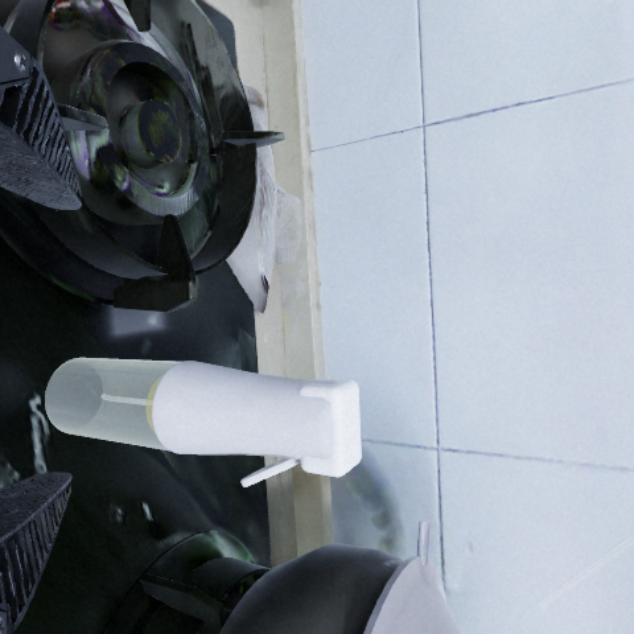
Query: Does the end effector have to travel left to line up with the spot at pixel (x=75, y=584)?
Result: Yes.
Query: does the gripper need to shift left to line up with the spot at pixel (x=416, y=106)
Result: No.
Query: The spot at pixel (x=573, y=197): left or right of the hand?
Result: right
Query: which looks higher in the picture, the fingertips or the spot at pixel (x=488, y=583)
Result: The fingertips.
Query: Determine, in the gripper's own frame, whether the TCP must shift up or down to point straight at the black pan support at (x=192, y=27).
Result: up
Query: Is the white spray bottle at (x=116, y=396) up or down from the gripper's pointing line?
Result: down
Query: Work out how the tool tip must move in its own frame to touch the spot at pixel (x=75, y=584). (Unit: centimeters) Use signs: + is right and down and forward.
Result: -6.8, 15.7, 13.3
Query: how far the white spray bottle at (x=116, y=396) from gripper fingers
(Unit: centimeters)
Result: 8.3
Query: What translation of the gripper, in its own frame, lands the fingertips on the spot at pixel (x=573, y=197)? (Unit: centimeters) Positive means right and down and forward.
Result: 30.6, -12.4, 24.6
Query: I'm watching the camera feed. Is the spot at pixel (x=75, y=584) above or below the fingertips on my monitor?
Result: Below.
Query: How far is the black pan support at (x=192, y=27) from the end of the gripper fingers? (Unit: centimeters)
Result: 28.0
